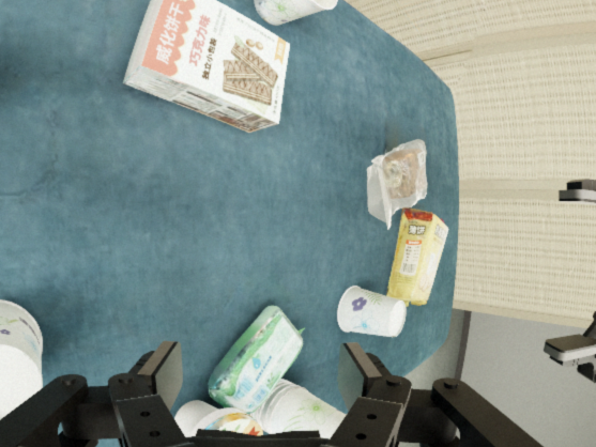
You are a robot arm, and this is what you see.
**If we only count the gripper's forward direction, how far is the green wet wipes pack from the fingertips, in cm? Roughly is fine.**
Around 21 centimeters forward.

**Horizontal alignment with the bagged bread near x=388, y=191 requires moving which way, left or right?**
I'd say right.

**State whether pixel x=271, y=24 appears left or right of the gripper.**
The answer is right.

**In the gripper frame, where vertically is the bagged bread near x=388, y=191 compared with the gripper's line of pointing, in cm? Roughly is fine.**
Move 10 centimeters up.

**vertical distance from gripper axis to pixel x=271, y=24 (tool frame), in cm? Roughly is fine.**
Approximately 31 centimeters up.

**What's the along-axis gap between the gripper tips and the bagged bread near x=388, y=191, in cm? Roughly is fine.**
Still 37 centimeters.

**So if I just push forward from here, do I pass within 4 centimeters of the green wet wipes pack?**
no

